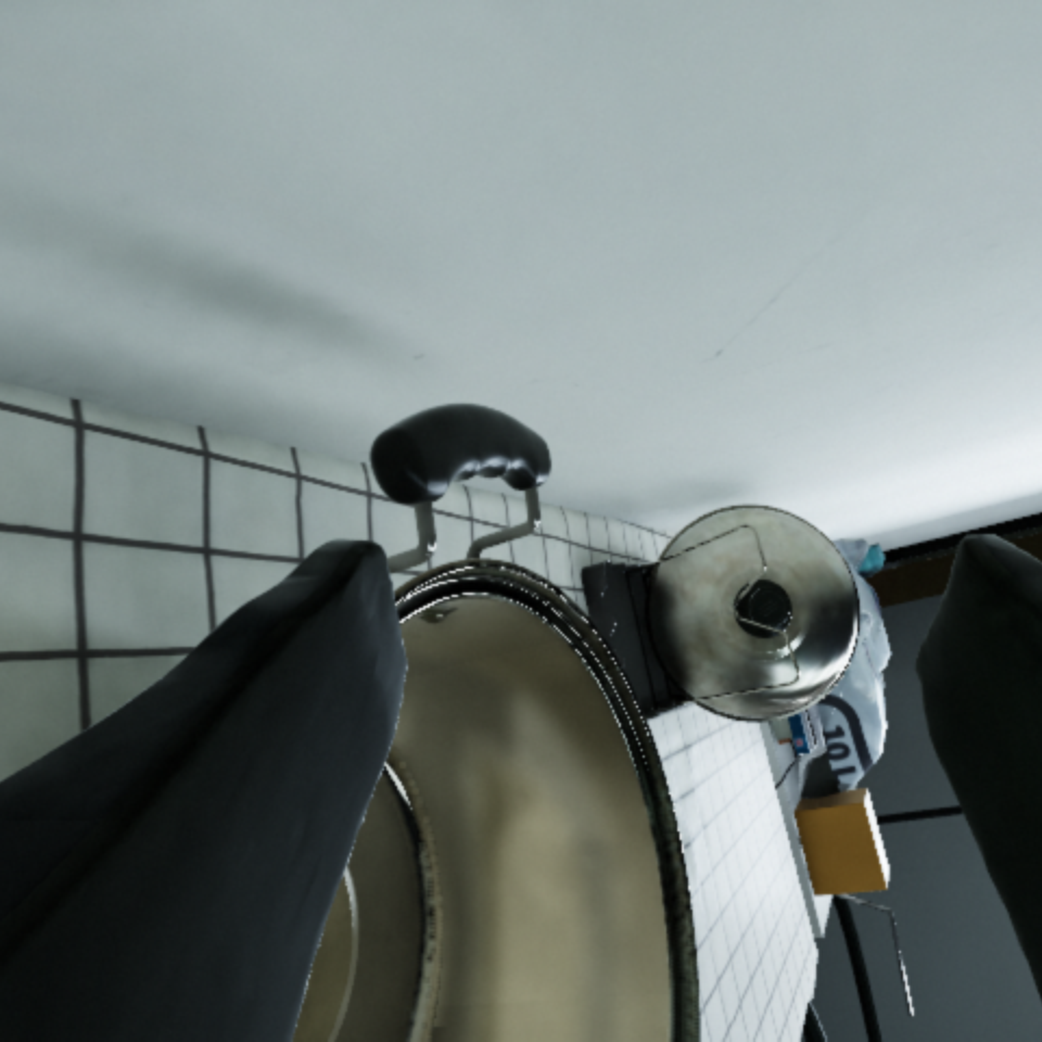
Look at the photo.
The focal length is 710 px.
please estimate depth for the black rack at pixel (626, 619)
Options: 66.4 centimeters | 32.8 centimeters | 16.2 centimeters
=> 66.4 centimeters
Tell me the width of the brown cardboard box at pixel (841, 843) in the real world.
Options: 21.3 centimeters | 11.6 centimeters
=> 11.6 centimeters
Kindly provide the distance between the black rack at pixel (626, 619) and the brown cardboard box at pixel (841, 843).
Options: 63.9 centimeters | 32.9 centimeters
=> 63.9 centimeters
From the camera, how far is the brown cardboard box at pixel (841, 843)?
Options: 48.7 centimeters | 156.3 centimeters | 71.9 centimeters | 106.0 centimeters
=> 106.0 centimeters
